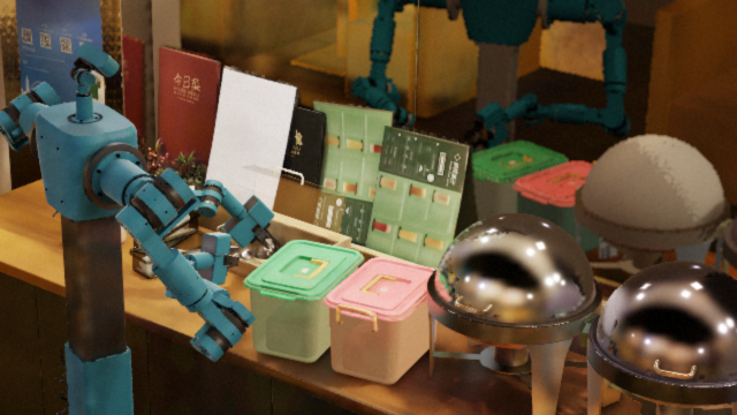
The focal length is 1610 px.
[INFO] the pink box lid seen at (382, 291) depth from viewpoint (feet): 14.3
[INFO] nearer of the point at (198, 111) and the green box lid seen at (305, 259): green box lid seen at (305, 259)
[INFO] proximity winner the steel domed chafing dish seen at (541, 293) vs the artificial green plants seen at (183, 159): steel domed chafing dish
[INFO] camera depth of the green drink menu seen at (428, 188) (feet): 15.7
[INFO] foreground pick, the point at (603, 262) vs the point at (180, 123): point at (603, 262)
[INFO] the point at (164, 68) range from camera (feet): 17.5
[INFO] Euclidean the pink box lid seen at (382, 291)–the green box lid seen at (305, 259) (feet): 1.0
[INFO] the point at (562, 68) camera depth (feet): 14.5
